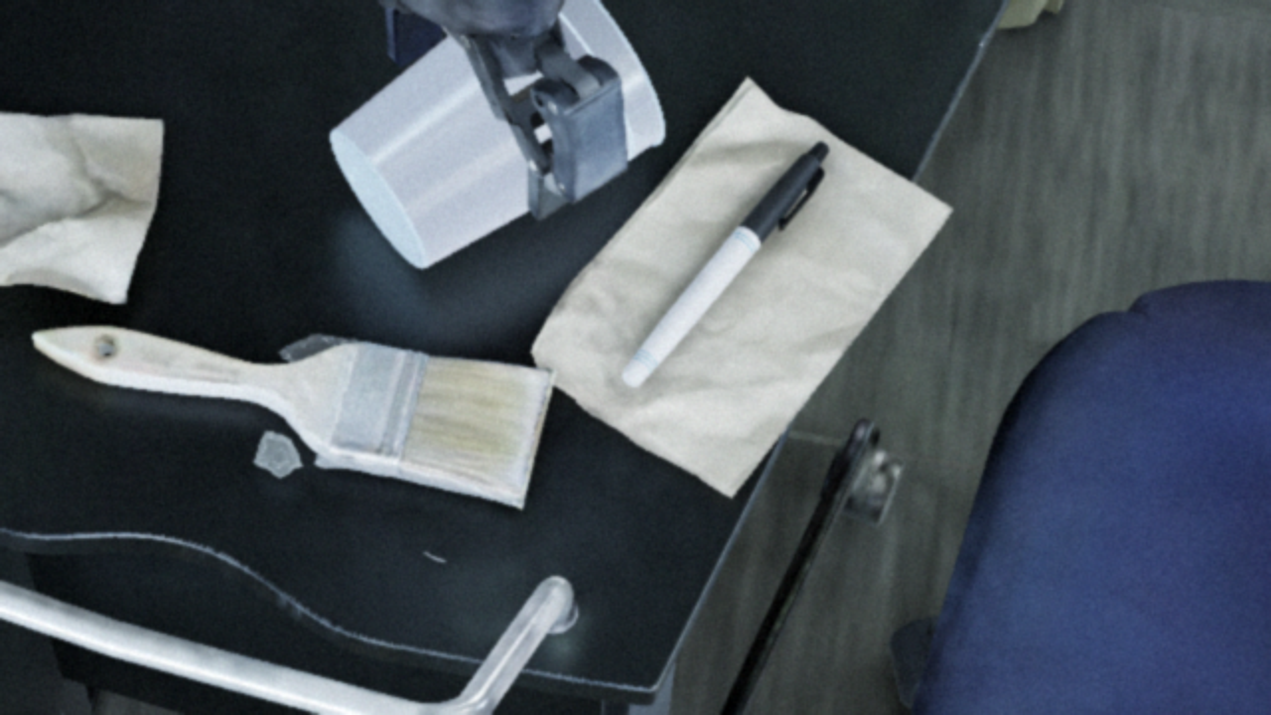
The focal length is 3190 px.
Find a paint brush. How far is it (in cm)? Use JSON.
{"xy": [485, 404], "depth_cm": 127.3}
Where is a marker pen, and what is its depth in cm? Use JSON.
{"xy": [692, 306], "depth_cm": 129.5}
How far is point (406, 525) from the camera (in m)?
1.259
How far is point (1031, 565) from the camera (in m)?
1.527
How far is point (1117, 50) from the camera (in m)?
2.258
